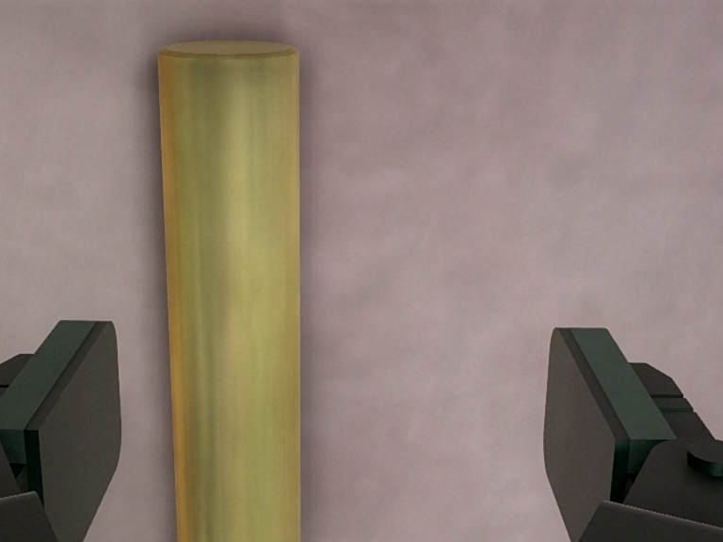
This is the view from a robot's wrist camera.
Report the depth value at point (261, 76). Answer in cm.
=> approximately 19.1 cm
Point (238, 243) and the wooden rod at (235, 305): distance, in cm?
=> approximately 1.2 cm
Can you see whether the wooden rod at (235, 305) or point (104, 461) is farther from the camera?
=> the wooden rod at (235, 305)
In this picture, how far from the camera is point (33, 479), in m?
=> approximately 0.119 m
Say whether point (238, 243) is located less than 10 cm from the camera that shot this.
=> nope
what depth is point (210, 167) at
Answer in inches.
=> approximately 7.7 in
